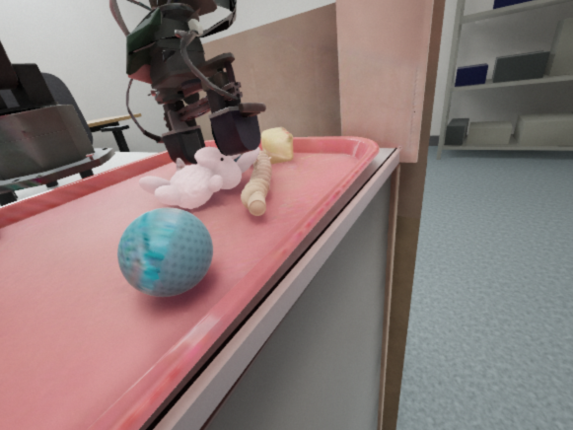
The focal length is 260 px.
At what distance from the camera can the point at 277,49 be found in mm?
352

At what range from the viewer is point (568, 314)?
0.940m

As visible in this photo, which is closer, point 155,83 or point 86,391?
point 86,391

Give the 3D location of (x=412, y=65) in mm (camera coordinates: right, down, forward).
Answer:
(125, -150, 272)

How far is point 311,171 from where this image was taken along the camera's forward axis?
0.263 metres

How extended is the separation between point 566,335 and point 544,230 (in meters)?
0.674

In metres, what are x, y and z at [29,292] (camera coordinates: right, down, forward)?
(-0.146, 0.044, 0.141)

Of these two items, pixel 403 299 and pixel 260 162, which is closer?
pixel 260 162

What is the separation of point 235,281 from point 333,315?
4.30 inches

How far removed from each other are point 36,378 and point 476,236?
1635 mm

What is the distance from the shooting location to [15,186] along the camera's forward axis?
0.264 meters

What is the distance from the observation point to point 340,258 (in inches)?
7.99

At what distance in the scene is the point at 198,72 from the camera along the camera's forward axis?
0.162 m

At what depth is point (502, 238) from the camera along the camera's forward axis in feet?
4.367

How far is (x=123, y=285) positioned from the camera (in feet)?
0.449

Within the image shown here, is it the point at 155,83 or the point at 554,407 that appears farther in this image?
the point at 554,407

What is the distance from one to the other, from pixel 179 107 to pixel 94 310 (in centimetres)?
18.5
